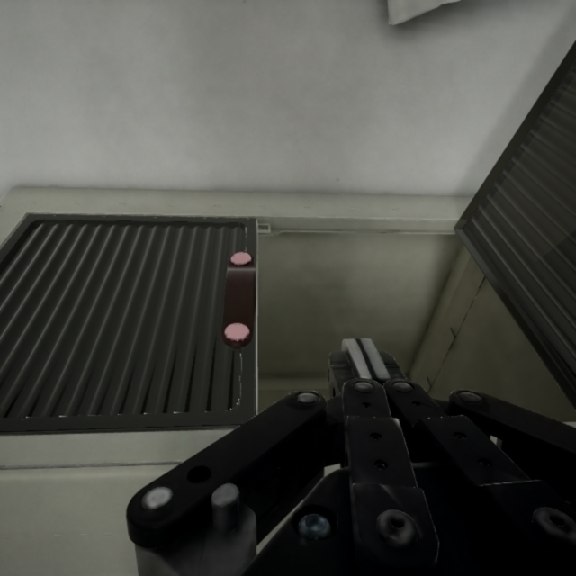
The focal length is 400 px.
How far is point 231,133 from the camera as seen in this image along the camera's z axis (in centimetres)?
35.3

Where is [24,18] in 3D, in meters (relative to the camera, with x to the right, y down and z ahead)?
(-0.190, -0.195, 0.290)

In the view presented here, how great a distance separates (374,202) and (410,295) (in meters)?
0.150

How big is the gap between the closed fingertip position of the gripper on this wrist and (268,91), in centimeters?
25.9

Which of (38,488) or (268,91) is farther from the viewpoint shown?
(268,91)

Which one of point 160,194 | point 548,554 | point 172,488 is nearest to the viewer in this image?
point 548,554

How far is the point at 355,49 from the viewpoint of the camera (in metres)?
0.315

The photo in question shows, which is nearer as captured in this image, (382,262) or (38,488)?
(38,488)

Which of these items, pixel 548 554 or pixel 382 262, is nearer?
pixel 548 554

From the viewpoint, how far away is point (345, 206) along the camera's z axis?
1.241 ft

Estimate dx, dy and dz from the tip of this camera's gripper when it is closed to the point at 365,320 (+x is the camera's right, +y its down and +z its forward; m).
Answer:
(0.072, 0.011, 0.345)

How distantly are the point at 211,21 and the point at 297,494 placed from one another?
1.058 feet

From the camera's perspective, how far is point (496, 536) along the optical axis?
0.228ft

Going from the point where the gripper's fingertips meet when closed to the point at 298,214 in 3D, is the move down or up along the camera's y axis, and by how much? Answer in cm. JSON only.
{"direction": "up", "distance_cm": 9.8}

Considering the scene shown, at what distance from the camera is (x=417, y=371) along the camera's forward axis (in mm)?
561

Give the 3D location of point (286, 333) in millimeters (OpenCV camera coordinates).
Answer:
(-2, 59, 519)

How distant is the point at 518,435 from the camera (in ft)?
0.328

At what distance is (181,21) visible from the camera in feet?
0.973

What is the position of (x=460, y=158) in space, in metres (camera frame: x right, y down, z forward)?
(0.164, -0.123, 0.381)

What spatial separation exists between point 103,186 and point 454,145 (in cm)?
33.1

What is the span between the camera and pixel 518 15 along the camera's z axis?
1.005 feet

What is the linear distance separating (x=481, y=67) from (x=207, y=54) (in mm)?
222

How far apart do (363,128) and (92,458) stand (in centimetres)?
32.1

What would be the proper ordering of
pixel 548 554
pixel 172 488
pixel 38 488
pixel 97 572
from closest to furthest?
1. pixel 548 554
2. pixel 172 488
3. pixel 97 572
4. pixel 38 488

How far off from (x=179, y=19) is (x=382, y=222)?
9.02 inches

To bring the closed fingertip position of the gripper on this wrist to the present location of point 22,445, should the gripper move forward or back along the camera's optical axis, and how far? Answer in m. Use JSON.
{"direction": "forward", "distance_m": 0.025}

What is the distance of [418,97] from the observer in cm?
34.2
